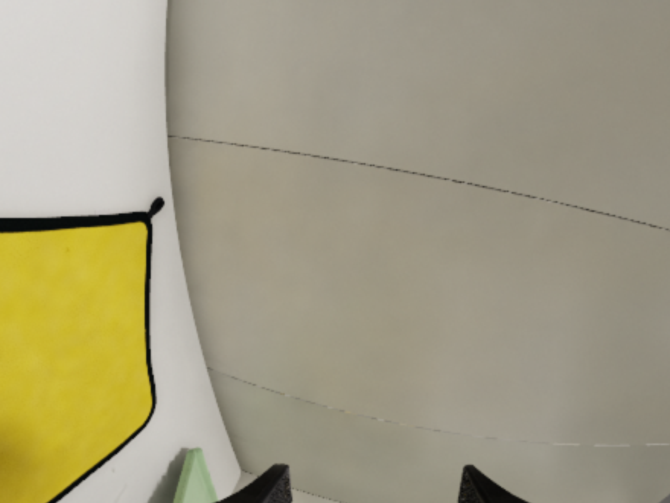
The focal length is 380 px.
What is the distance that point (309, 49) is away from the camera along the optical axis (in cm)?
33.7

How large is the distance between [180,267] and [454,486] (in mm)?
636

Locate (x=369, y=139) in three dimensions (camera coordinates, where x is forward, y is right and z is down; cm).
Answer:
(36.2, 3.3, -11.2)

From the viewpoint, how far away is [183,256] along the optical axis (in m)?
0.513

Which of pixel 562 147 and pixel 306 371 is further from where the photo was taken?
pixel 306 371

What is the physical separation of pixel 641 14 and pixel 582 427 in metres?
0.569

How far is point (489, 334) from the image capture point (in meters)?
0.421

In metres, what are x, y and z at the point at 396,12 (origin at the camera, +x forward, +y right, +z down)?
(0.296, 0.052, -0.220)

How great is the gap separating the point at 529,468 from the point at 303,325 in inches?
19.04

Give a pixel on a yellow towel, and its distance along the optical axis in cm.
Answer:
(34, 374), 26.8 cm

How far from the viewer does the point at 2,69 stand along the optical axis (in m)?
0.189

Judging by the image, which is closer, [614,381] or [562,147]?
[562,147]

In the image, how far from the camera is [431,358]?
46.3 centimetres

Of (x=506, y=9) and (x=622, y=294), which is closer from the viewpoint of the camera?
(x=506, y=9)

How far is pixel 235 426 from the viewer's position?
0.707 metres

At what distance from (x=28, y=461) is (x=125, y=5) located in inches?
18.24

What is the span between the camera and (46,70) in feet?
0.760

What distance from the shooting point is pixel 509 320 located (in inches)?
15.93
